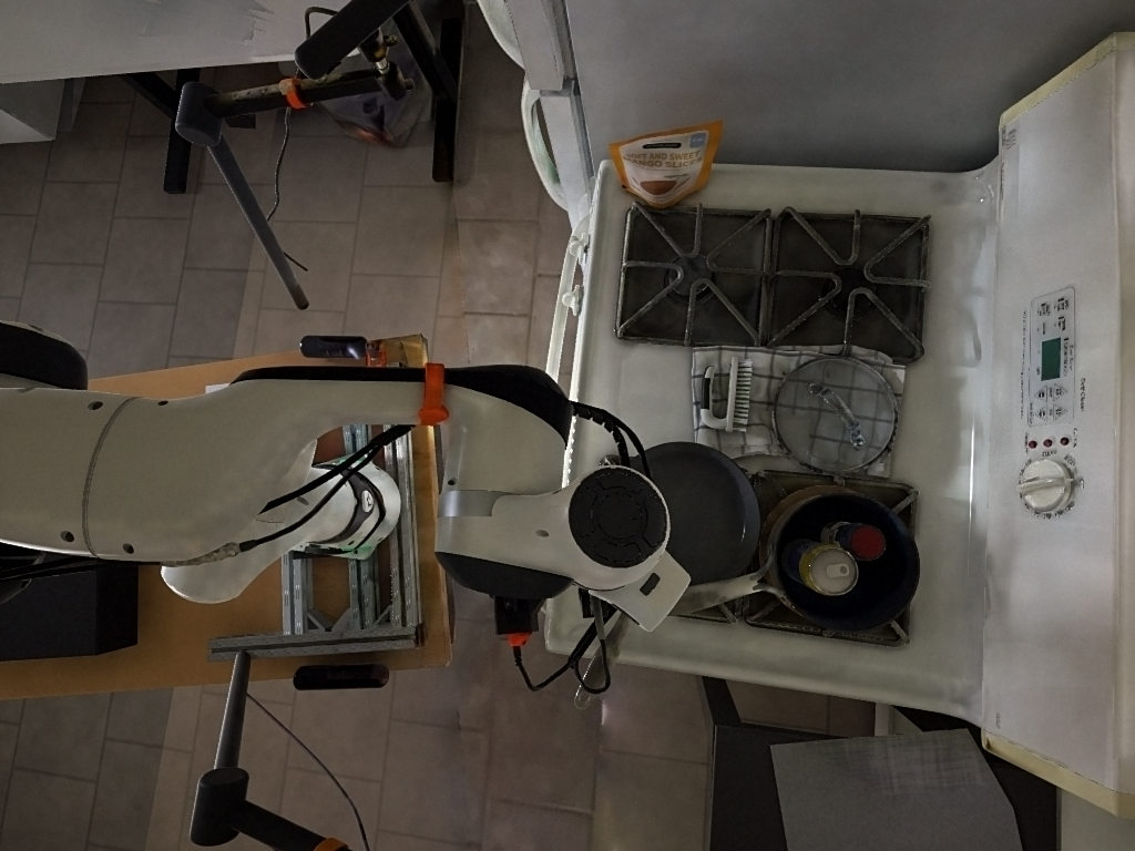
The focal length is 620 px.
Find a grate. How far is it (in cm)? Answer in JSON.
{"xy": [635, 205], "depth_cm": 93.7}
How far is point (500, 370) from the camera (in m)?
0.482
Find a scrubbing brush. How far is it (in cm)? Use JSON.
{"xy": [743, 379], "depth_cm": 87.1}
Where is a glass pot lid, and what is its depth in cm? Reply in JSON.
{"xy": [857, 418], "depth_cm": 85.7}
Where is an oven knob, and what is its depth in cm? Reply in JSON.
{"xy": [1054, 491], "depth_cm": 63.1}
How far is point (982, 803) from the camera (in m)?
0.947
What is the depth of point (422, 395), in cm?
46.9
